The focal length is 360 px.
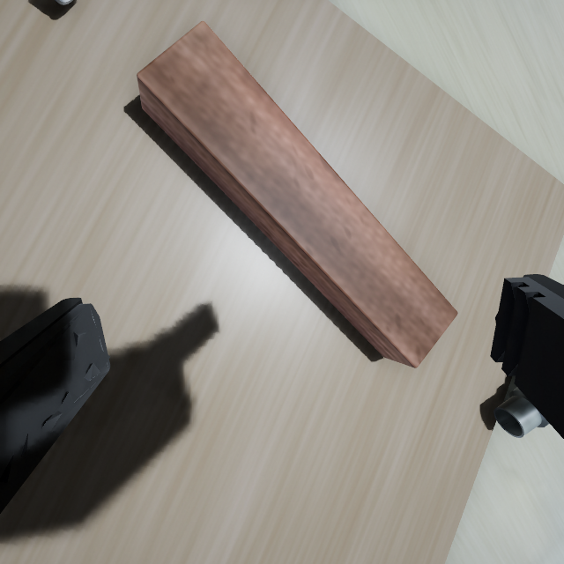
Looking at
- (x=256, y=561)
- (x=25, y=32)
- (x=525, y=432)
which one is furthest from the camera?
(x=525, y=432)

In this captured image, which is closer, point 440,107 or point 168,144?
point 168,144

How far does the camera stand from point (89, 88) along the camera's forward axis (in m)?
0.172

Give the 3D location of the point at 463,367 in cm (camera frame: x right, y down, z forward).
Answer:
(11.8, 5.6, 23.6)

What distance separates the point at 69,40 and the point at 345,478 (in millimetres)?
268

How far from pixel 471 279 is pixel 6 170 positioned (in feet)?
0.861

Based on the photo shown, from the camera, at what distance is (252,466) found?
0.639 feet

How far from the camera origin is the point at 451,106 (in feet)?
0.767

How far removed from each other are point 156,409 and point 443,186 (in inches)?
8.39

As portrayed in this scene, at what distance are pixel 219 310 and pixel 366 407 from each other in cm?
10.4

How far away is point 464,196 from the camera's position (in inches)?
9.31

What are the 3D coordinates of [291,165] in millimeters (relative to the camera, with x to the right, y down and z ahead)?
(4, -55, 170)

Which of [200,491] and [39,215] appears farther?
[200,491]

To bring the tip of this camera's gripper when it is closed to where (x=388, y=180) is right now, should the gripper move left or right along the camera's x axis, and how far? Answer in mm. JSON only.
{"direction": "right", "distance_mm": 61}

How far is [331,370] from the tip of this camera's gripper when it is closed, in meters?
0.149

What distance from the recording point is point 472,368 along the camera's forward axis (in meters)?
0.238

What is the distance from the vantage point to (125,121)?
17.7 cm

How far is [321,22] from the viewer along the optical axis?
0.680ft

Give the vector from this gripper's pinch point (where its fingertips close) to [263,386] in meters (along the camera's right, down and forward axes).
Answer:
(-0.013, 0.048, 0.129)

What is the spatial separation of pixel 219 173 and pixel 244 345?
0.291ft

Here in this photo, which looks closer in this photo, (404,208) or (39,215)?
(39,215)

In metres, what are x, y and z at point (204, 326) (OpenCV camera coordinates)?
(-0.040, 0.023, 0.188)

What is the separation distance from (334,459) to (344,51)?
0.774 feet

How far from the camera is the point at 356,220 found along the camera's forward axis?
0.180 m

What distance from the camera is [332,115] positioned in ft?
0.686

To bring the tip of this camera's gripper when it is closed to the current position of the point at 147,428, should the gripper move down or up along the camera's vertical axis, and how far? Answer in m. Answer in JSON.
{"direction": "down", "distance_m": 0.064}

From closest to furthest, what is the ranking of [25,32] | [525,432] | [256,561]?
[25,32] < [256,561] < [525,432]
